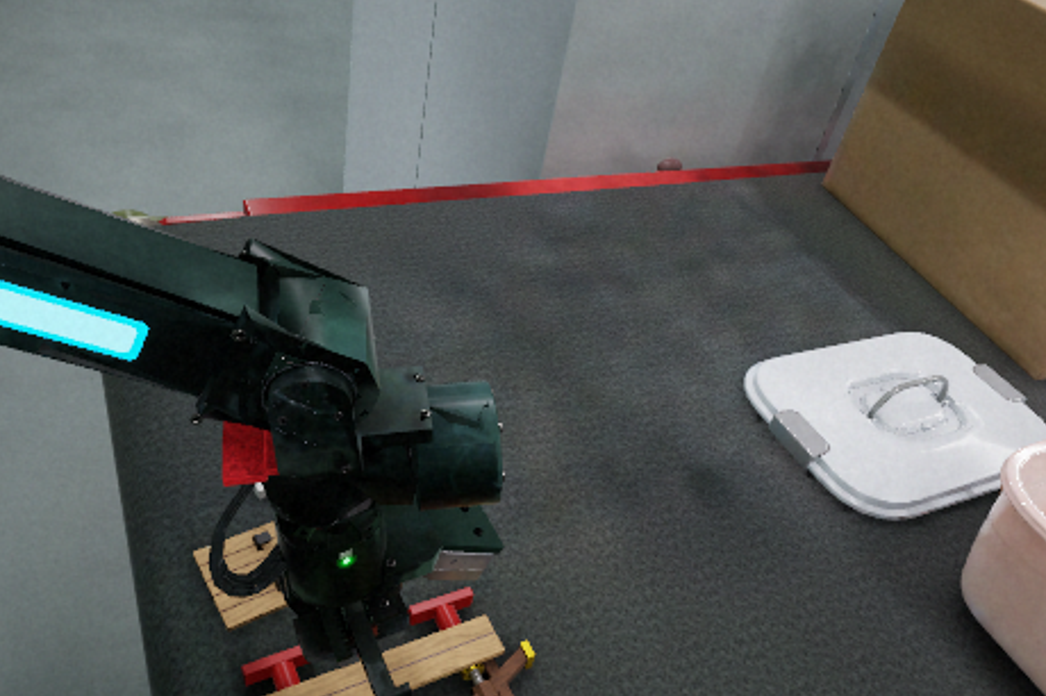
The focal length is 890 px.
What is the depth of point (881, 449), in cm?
86.5
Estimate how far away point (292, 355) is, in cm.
36.4
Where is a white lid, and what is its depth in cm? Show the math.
Position in the image: (894, 415)
Edge pixels: (830, 348), (977, 495)
Span in the image = √((977 - 830)² + (495 - 348)²) = 208 px
Actual span ≈ 21.5 cm
Depth = focal length · actual span / span in the image = 890 · 21.5 / 208 = 92.0 cm
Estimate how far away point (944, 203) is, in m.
1.142
